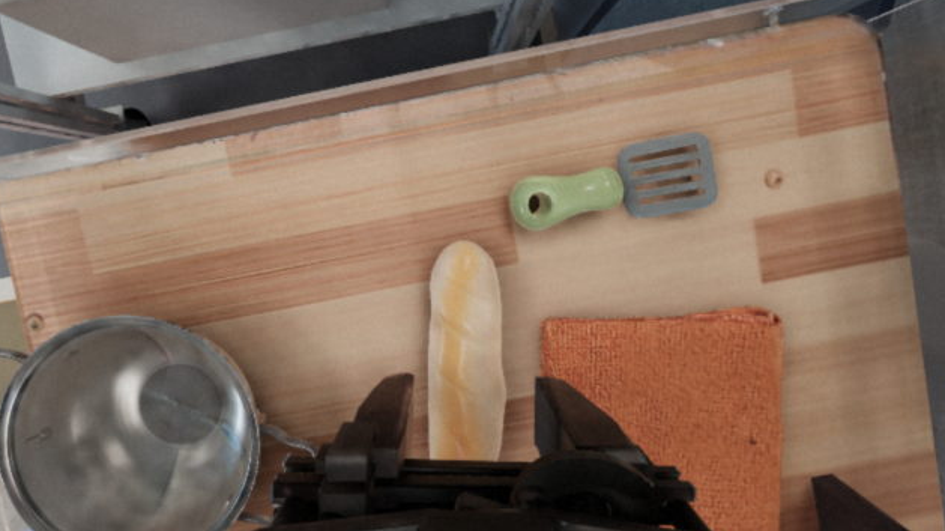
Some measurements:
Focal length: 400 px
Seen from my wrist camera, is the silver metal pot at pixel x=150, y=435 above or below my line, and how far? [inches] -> down: 1.3
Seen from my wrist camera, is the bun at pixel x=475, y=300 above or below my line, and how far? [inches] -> up: 1.3
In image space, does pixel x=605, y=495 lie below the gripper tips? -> yes
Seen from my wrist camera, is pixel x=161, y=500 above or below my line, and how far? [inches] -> down: 2.2
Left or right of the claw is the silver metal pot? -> left
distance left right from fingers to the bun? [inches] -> right: 0.1
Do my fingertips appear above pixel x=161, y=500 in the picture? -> yes
